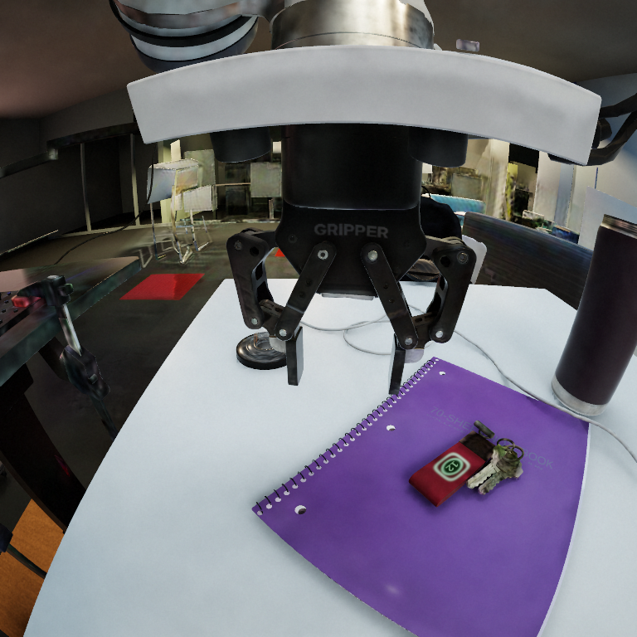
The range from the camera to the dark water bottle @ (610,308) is 21.5 cm.
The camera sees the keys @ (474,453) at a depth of 21.3 cm.
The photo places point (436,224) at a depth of 87.8 cm.
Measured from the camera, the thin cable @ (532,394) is 27.4 cm away.
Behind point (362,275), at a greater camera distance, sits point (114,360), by 138.1 cm.
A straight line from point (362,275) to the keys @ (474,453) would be 16.9 cm long.
